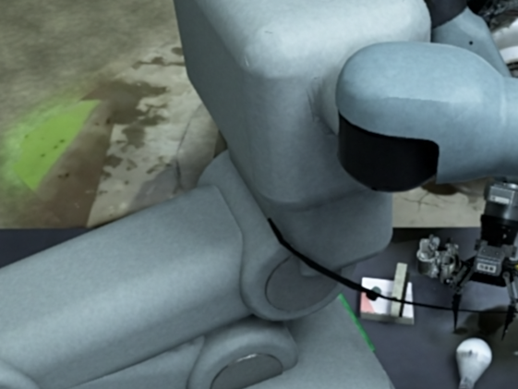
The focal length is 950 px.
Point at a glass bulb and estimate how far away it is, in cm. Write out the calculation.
Pixel: (469, 365)
Edges: (473, 338), (473, 383)
Size in the image = 383 - 338 = 45 px
Real size: about 7.3 cm
Depth = focal length * real size / size in the image = 950 * 7.3 / 45 = 154.1 cm
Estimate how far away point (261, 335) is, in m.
1.195
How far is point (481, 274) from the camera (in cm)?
154.4
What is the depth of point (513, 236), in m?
1.525
